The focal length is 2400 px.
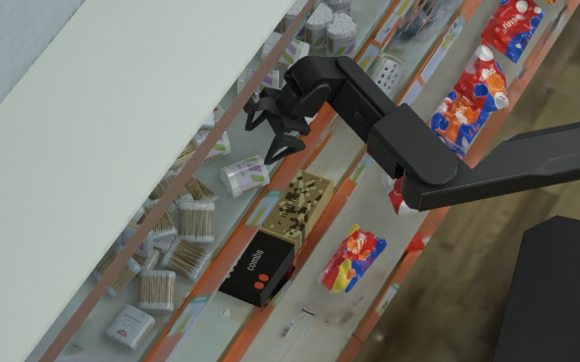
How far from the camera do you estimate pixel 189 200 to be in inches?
171.15

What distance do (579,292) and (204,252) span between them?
119.6cm

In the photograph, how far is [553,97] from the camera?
5862 mm

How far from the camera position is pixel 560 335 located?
514.6 centimetres

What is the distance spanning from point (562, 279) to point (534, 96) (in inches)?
29.80

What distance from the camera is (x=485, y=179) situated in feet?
13.721

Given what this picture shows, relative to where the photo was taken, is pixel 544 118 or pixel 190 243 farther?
pixel 544 118

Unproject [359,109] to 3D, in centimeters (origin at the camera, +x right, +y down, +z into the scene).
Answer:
(12.4, -12.7, 425.7)

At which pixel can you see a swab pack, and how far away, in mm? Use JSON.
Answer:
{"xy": [131, 323], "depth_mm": 4232}

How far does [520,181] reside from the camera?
4209mm

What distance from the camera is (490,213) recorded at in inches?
222.45

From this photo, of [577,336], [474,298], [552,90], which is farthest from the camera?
[552,90]

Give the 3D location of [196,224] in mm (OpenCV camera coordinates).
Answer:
(-169, 78, 4340)

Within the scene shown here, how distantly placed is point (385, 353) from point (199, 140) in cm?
113.8

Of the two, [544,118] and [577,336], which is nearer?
[577,336]

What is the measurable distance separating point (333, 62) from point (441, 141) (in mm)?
256

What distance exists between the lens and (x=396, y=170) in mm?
4223

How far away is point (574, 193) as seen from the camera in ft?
18.659
